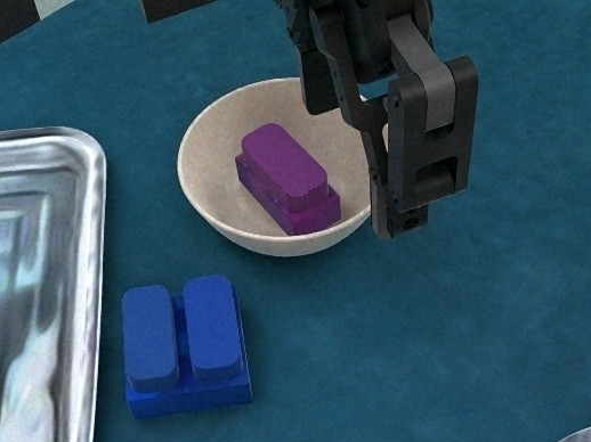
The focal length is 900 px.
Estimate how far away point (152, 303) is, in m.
0.46
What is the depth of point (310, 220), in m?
0.49
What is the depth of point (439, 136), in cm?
28.8
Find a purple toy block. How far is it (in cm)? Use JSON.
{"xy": [294, 173], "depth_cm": 48.2}
